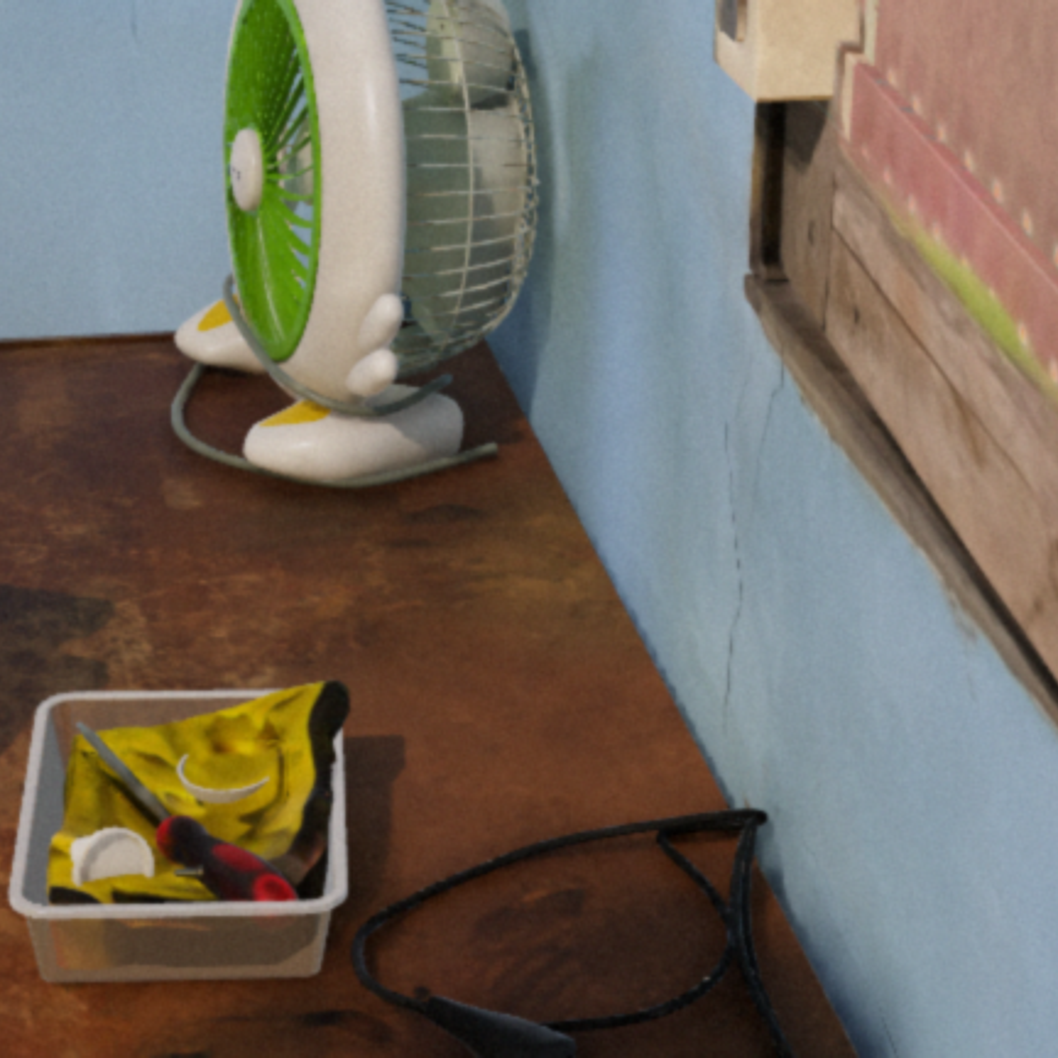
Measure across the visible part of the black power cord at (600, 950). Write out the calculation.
Actual size ≈ 14.2 cm
Opposite edges: (358, 978), (751, 934)
Size in pixels = √((751 − 358)² + (978 − 934)²) = 395 px
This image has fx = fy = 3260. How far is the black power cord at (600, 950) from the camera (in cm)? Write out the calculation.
Distance = focal length × actual size ÷ size in pixels = 3260 × 14.2 ÷ 395 = 117.2 cm
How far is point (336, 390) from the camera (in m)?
1.54
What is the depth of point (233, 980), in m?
1.15
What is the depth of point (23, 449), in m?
1.58
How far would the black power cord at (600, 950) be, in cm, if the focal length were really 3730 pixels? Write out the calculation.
Distance = focal length × actual size ÷ size in pixels = 3730 × 14.2 ÷ 395 = 134.1 cm
